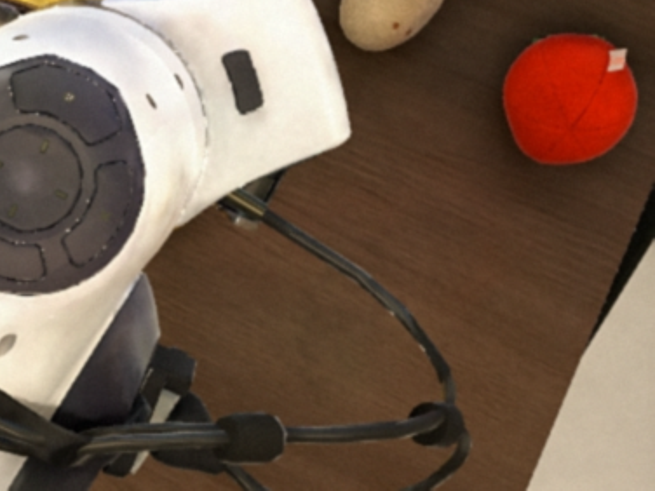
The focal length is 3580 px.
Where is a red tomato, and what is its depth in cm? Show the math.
Position in the image: (579, 86)
Edges: (503, 98), (637, 98)
Size in pixels = 637 − 503 = 134 px
True size ≈ 5.4 cm
Distance from the camera = focal length × true size ÷ size in pixels = 3580 × 5.4 ÷ 134 = 144.3 cm
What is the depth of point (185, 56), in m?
1.19
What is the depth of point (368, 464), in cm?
146.6
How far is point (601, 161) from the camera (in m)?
1.49
